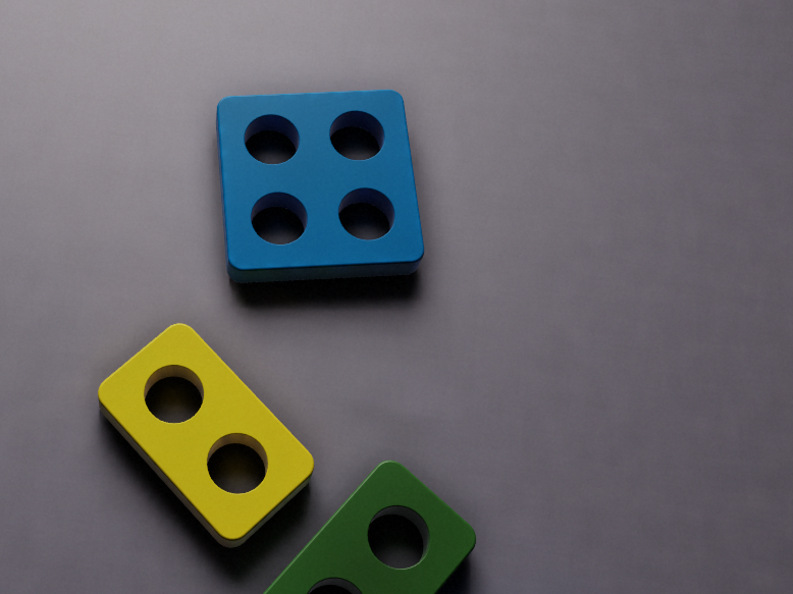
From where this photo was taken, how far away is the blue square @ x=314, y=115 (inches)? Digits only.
13.5
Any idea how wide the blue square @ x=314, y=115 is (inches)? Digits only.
1.8
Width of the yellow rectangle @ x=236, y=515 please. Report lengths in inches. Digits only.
1.0
